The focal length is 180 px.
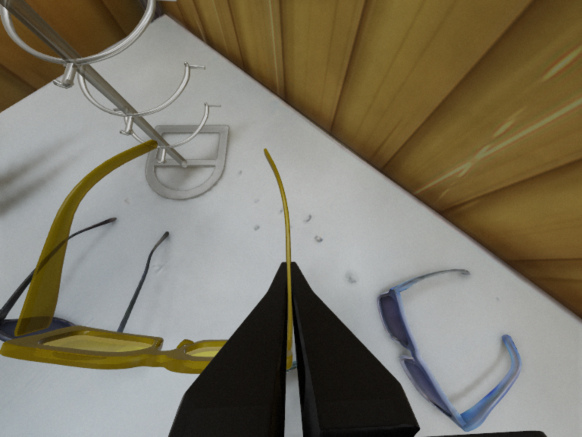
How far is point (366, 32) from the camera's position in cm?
18.8

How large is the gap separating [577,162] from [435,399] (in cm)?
27.0

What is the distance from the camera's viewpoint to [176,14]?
0.409m

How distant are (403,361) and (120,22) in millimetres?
871

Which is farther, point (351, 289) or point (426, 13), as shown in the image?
point (351, 289)

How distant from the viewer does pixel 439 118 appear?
200mm

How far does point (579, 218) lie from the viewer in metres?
0.179

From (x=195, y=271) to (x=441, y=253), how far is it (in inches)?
14.63

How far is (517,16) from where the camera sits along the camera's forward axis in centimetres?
12.4

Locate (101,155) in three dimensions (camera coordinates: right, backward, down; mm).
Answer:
(-342, -323, -114)

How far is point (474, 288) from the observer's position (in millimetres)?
257

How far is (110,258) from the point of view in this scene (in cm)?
27.3

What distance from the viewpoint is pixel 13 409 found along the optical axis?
22.4 centimetres

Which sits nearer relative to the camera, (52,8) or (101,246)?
(101,246)

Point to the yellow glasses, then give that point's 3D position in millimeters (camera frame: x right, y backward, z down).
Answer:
(146, 349), at (-84, -103, 76)

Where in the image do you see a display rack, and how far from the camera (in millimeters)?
[96, 80], 164 millimeters

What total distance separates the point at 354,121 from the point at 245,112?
204mm

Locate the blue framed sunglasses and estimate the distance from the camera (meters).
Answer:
[391, 305], 0.227 meters

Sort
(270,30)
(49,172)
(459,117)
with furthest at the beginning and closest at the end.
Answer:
(49,172) > (270,30) > (459,117)

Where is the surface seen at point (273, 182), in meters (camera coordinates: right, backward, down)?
(-0.030, -0.305, -0.061)
